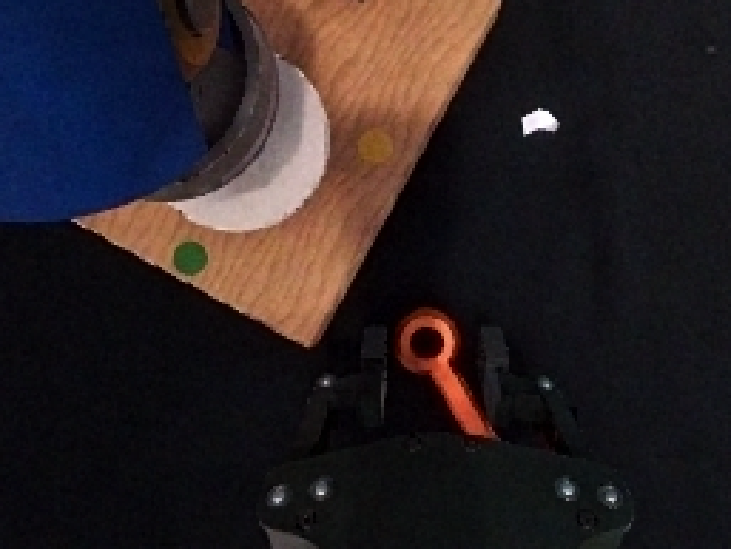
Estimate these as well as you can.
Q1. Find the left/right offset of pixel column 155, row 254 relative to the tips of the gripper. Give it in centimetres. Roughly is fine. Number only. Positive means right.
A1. -10

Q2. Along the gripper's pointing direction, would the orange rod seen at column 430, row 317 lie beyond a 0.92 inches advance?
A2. No

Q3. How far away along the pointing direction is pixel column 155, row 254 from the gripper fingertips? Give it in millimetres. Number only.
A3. 20

